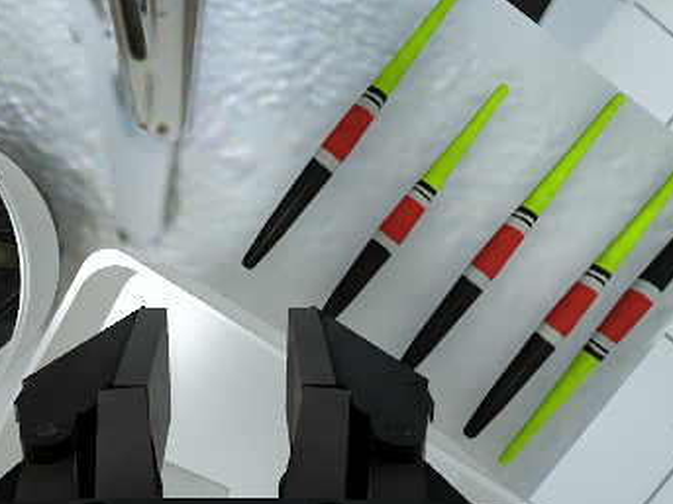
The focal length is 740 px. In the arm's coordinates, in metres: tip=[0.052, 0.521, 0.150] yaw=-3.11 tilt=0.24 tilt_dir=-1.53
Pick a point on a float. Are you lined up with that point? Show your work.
Float: pixel (505, 391)
Spot straight below the gripper: (233, 306)
Gap right in the image ≈ 0.097 m
Gap up in the image ≈ -0.030 m
Image right, in the arm's axes = (cos(yaw), sin(yaw)) = (cos(-3.11), sin(-3.11)) = (-1.000, -0.032)
Image up, in the arm's axes = (-sin(yaw), cos(yaw)) = (0.032, -1.000)
Move = gap right × image right + gap up × image up = 0.097 × (-1.000, -0.032) + (-0.030) × (0.032, -1.000) = (-0.098, 0.027) m
New position = tip + move = (0.052, 0.521) + (-0.098, 0.027) = (-0.046, 0.548) m
Distance to move = √((-0.098)² + 0.027²) = 0.102 m
Lined up (within 0.02 m)? 0.102 ≥ 0.02, so no
